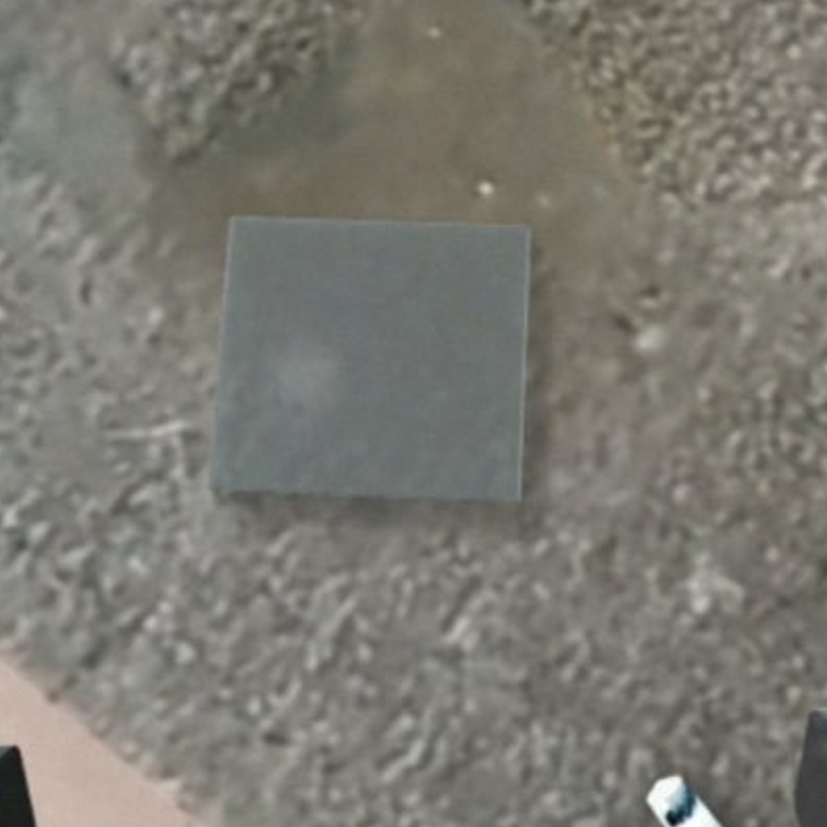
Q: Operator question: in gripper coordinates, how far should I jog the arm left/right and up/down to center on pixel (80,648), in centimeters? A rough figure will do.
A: Left by 7 cm / down by 5 cm.
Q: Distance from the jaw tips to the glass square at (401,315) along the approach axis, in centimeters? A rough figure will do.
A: About 12 cm.
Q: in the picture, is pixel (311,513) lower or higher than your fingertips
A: Higher.
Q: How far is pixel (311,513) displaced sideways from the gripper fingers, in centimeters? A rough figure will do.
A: Left by 2 cm.
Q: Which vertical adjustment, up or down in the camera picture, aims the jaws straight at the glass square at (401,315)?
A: Up.
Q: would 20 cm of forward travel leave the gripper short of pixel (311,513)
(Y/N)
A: N.
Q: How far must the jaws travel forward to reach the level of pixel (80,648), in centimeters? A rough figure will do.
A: About 9 cm.
